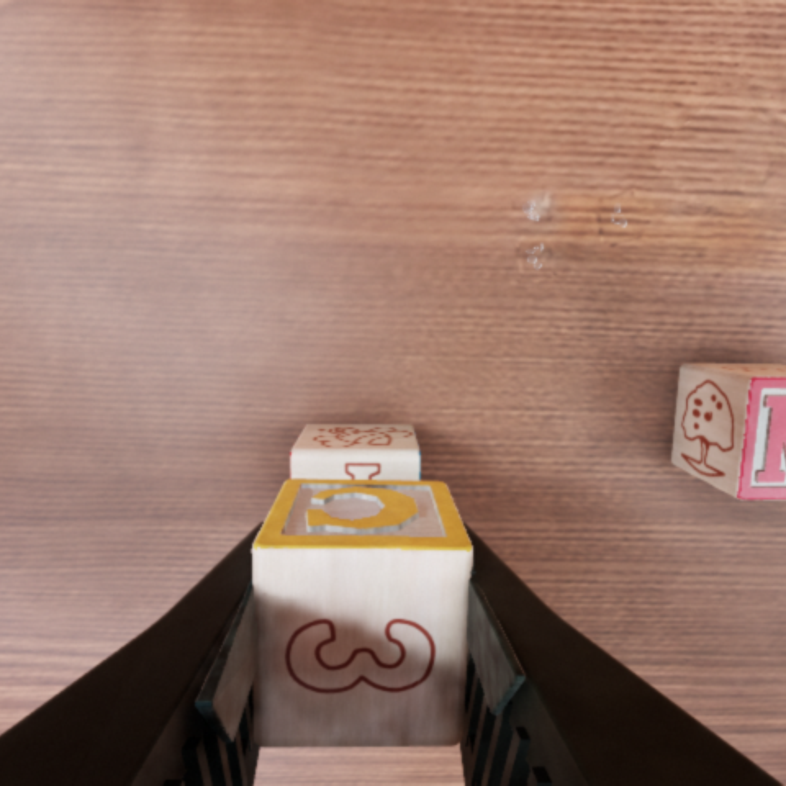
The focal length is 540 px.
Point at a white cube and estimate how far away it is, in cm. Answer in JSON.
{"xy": [392, 675], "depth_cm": 7.5}
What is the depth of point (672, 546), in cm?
16.3
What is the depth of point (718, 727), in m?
0.173
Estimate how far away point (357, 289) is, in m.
0.148
